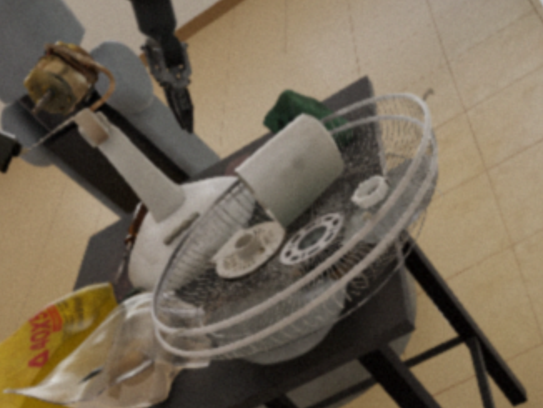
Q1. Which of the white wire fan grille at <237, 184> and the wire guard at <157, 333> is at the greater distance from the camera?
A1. white wire fan grille

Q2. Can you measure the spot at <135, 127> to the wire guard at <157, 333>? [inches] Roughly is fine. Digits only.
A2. 28

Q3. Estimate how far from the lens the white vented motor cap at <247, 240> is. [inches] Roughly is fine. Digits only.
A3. 46

